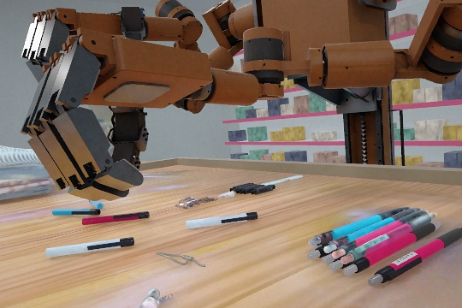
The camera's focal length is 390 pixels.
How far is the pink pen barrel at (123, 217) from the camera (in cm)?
50.1
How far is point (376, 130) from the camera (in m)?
1.191
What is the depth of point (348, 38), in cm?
93.0
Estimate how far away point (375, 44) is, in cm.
62.9
